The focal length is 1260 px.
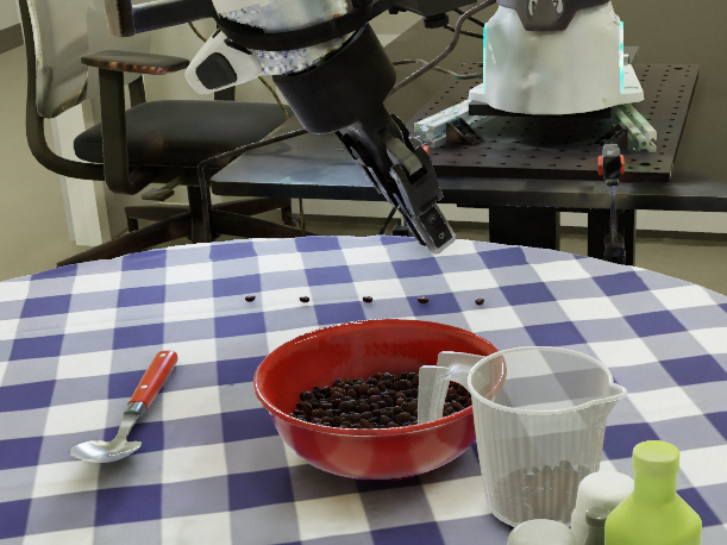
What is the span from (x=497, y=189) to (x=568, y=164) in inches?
3.18

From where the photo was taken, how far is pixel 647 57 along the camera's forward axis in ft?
5.63

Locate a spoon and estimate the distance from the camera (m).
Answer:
(144, 400), 0.898 m

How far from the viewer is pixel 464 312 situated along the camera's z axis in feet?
3.39

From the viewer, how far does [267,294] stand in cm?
109.4

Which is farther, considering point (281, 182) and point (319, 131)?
point (281, 182)

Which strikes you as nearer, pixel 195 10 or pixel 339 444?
pixel 339 444

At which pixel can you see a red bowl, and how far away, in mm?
[312, 443], 765 mm

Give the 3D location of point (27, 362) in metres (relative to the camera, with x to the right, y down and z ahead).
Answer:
(-0.261, 0.070, 0.993)

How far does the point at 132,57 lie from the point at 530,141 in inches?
59.03

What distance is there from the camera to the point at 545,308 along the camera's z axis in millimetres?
1031

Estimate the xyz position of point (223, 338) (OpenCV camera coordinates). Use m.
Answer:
(-0.112, 0.053, 1.013)

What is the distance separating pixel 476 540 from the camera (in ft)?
2.38

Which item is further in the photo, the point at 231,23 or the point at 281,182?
the point at 281,182

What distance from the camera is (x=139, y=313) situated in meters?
1.07

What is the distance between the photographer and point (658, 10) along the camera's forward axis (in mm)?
2033

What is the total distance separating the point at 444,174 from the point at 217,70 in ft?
1.50

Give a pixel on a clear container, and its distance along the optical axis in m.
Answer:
(550, 423), 0.690 m

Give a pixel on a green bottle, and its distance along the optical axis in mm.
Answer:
[643, 524], 575 mm

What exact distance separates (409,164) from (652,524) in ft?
1.11

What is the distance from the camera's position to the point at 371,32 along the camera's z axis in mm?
846
